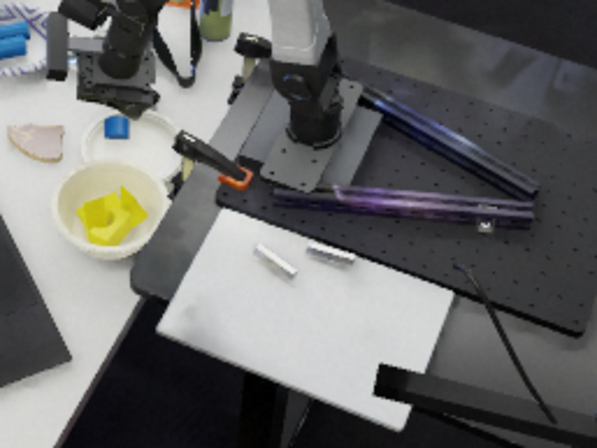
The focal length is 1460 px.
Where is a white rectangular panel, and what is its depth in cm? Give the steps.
Position in the image: (377, 305)
Edges: (188, 271), (427, 362)
Size in the image = √((427 - 188)² + (362 - 271)²) = 256 px
True size ≈ 29.0 cm
Depth = focal length × true size / size in the image = 1460 × 29.0 / 256 = 165.4 cm
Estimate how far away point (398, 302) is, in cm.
168.5
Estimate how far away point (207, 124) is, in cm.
208.8
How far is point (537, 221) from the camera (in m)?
1.761
